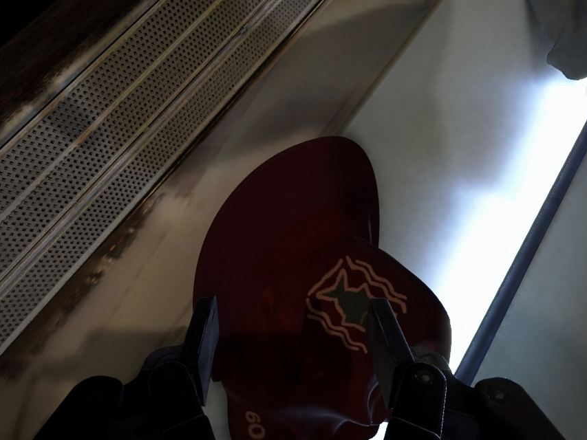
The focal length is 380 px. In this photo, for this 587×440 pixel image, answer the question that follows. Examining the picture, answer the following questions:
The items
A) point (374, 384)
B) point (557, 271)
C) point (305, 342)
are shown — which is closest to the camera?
point (305, 342)

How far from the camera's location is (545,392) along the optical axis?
1.494ft

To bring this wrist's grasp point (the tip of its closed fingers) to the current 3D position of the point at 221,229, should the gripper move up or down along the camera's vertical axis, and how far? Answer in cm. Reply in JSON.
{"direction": "up", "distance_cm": 3.2}

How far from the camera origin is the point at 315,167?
0.811 ft

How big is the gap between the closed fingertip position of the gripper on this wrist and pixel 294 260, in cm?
8.8

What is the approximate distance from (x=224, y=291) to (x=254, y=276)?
2.3 centimetres

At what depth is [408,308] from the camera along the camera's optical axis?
263 mm

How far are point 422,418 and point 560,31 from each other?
523mm

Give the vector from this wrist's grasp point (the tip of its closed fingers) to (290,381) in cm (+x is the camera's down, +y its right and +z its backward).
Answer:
(6.9, -0.2, -8.4)

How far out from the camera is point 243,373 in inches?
9.38

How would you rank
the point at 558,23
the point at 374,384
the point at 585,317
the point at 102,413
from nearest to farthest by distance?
the point at 102,413, the point at 374,384, the point at 558,23, the point at 585,317

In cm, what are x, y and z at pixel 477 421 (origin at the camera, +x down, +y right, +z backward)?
(5.7, 5.2, -10.8)

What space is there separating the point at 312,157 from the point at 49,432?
19.1 cm

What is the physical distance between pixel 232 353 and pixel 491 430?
6.38 inches

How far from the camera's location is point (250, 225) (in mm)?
221

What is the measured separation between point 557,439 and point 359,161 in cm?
21.1

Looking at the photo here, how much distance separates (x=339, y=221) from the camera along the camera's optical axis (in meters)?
0.276

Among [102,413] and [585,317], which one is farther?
[585,317]

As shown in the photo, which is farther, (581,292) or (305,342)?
(581,292)

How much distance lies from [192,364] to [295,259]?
0.449 feet

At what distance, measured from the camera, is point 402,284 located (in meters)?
0.269

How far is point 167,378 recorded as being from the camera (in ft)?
0.361

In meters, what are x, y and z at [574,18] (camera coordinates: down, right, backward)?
(-0.234, 0.326, -0.443)

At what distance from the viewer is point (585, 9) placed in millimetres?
436

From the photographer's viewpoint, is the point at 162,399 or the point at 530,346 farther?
the point at 530,346

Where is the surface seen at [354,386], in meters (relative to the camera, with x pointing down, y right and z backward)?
(0.115, 0.042, -0.260)

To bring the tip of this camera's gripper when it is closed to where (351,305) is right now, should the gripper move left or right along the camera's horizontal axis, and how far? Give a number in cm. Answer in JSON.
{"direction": "right", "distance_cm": 3.9}
